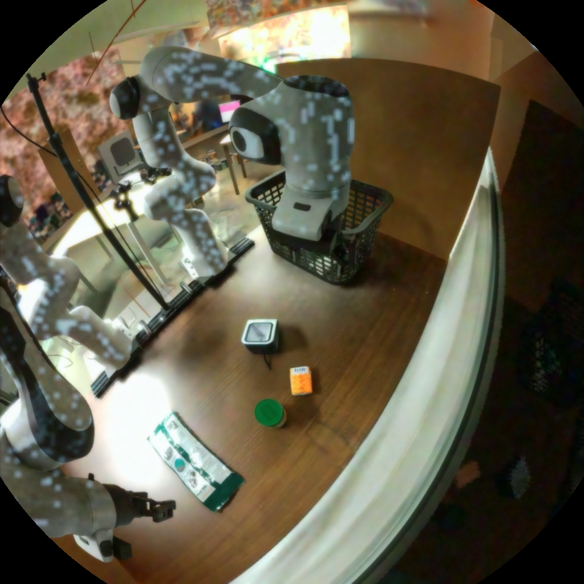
Which is closer: the surface at <181, 423>, the surface at <246, 482>? The surface at <246, 482>
What's the camera-distance offset of the barcode scanner at <253, 337> beyond the surface at <206, 73>? 0.400m
what is distance of the grey plastic basket at <386, 195> to the camera 0.662m
